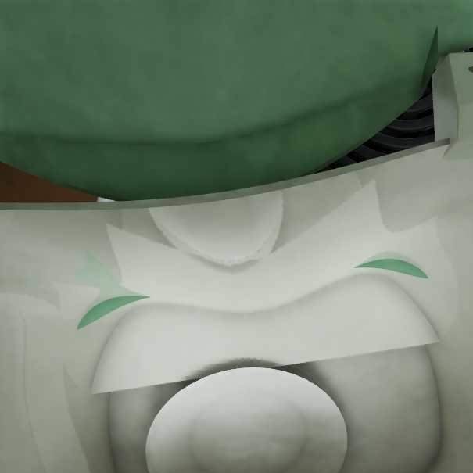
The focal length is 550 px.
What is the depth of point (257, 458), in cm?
34.2
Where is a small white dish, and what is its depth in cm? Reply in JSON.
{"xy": [274, 451], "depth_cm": 34.3}
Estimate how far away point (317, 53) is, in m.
0.12
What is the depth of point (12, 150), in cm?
13.5
